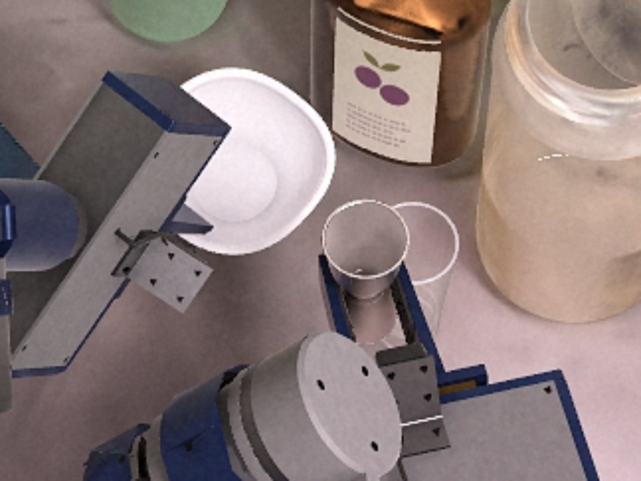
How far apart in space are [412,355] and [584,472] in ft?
0.32

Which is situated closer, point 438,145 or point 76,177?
point 76,177

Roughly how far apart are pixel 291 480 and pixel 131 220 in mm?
411

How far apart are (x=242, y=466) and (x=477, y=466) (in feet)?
1.11

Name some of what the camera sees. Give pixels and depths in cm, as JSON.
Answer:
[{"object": "steel jigger", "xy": [359, 240], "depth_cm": 201.9}, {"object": "brown liqueur bottle", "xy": [422, 86], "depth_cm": 213.9}, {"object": "large clear glass jar", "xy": [572, 42], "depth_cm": 212.6}]

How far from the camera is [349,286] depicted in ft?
6.54

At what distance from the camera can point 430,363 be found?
1940 millimetres

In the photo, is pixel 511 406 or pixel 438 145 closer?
pixel 511 406

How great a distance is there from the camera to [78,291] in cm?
200.5

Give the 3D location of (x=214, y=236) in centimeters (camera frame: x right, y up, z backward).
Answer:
(-5.6, 0.2, -216.0)

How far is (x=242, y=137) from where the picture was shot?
2.19m

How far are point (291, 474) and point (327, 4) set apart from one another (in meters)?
0.54

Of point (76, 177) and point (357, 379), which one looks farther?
point (76, 177)

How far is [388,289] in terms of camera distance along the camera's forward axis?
2043mm

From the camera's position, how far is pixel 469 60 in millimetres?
2125

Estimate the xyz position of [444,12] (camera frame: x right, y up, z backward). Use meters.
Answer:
(0.063, 0.116, -2.087)

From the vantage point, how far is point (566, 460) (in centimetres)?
194.2

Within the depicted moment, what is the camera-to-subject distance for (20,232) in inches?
74.35
